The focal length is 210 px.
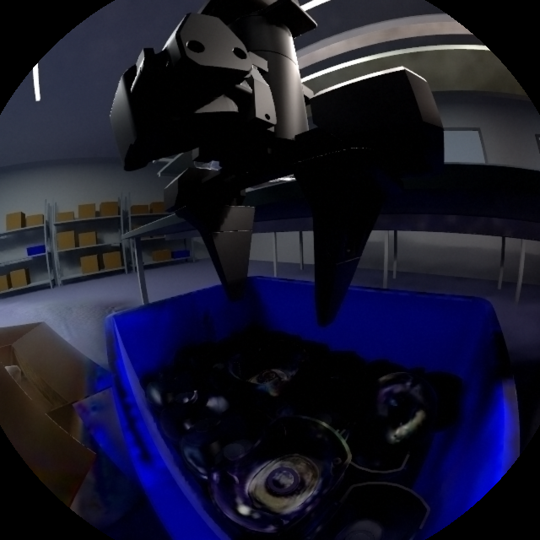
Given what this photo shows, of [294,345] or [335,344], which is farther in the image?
[335,344]

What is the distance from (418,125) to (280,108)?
72mm

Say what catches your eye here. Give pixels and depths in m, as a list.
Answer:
- black speaker half shell (405, 399): 0.118 m

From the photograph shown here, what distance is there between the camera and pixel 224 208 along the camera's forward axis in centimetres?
14.7

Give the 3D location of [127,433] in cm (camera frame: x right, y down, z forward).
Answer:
(-9.0, 10.3, 8.6)

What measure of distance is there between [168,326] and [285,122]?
1.408 ft

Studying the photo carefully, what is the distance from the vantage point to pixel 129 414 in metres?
0.103

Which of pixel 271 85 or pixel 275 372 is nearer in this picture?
pixel 271 85

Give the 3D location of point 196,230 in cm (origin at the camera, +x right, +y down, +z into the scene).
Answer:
(-40.3, -21.4, 111.3)

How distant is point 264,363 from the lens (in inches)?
9.43

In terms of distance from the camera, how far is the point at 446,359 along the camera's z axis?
0.747ft

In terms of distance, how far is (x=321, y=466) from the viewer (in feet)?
0.326

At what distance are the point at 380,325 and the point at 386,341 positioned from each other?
2.9cm

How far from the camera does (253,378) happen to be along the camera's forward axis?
0.215 metres

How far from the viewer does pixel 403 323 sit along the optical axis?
284mm

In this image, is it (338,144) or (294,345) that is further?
(294,345)

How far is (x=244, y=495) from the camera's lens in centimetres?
8.3

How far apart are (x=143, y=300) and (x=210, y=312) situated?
1.110m
